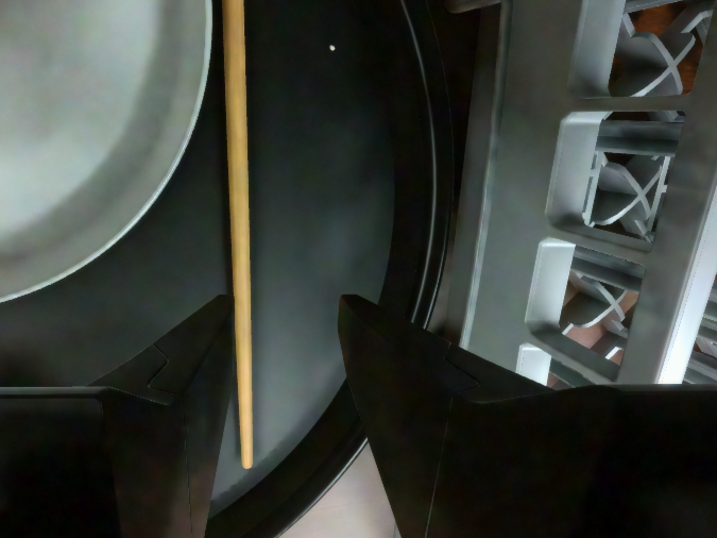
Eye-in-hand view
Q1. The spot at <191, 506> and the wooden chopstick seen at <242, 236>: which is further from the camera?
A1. It's the wooden chopstick seen at <242, 236>.

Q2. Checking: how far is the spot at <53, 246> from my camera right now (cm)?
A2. It's about 13.0 cm away.

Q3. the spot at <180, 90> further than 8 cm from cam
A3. yep

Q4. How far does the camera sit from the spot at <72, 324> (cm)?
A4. It's roughly 14.9 cm from the lens.

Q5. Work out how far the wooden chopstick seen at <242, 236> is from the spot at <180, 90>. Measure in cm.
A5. Somewhere around 5.8 cm.

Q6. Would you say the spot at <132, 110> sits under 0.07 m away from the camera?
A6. nope

